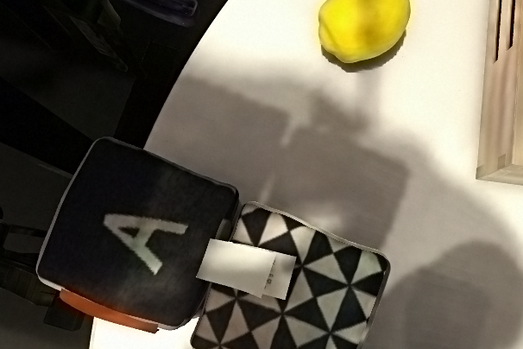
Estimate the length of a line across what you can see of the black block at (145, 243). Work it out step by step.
Physical size ≈ 11.8 cm
Edge pixels: (57, 208), (283, 299)
Apparent size = √((283 − 57)² + (299 − 208)²) = 244 px
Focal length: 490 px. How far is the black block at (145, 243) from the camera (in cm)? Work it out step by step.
Distance from the camera = focal length × physical size ÷ apparent size = 490 × 11.8 ÷ 244 = 23.7 cm
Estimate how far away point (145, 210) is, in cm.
23.8
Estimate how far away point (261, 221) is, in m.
0.242
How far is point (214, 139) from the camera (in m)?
0.327
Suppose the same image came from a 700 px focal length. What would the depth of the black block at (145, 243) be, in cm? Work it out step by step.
Distance from the camera = focal length × physical size ÷ apparent size = 700 × 11.8 ÷ 244 = 33.9 cm
